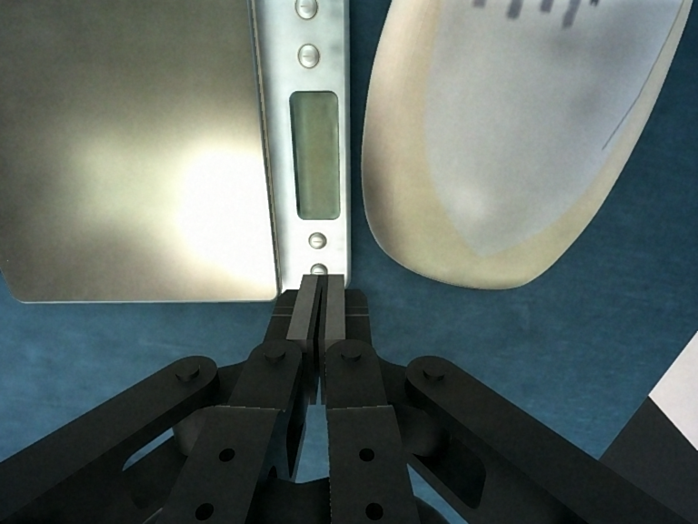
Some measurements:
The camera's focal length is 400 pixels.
- the surface at (414, 340) ↔ the surface at (495, 287) distance: 7 cm
- the surface at (505, 441) ↔ the surface at (487, 171) distance: 6 cm
- the surface at (540, 180) ↔ the surface at (251, 32) distance: 8 cm
- foreground pick, the surface at (251, 80) vs the surface at (414, 340): the surface at (251, 80)
- which nearer the surface at (495, 287) or the surface at (505, 441): the surface at (505, 441)
- the surface at (251, 32) camera depth: 11 cm
- the surface at (540, 180) depth: 9 cm
- range to the surface at (487, 171): 9 cm
